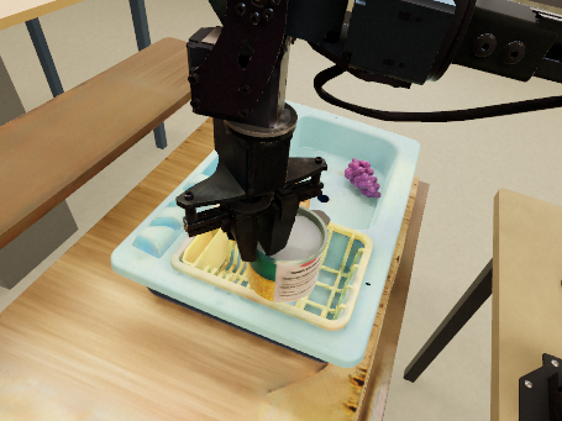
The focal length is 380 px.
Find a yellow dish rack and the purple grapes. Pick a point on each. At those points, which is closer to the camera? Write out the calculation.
Yellow dish rack: pixel (210, 248), depth ≈ 38.4 cm
Purple grapes: pixel (364, 173), depth ≈ 54.5 cm
Compare the depths: 38.4 < 54.5
Answer: yellow dish rack
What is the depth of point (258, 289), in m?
0.305
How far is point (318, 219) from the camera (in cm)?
30.4
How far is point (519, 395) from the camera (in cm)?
43.9
